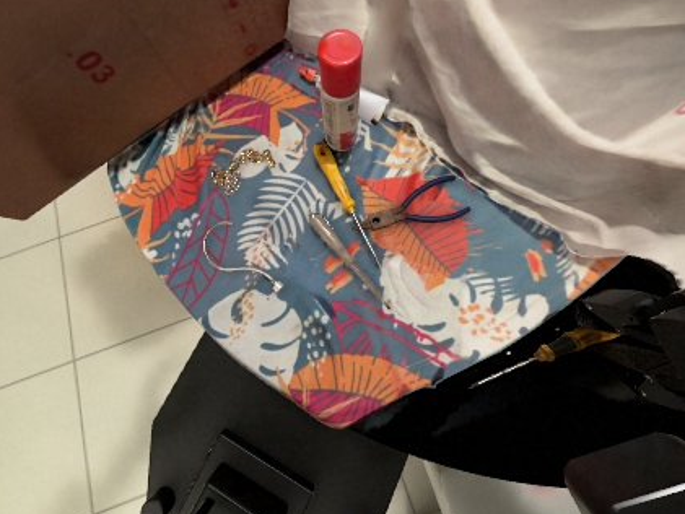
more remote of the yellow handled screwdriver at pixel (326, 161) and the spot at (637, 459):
The yellow handled screwdriver at pixel (326, 161).
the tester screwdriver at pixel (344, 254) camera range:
33 centimetres.
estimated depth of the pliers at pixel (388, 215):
33 centimetres.
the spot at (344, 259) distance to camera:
33 centimetres.
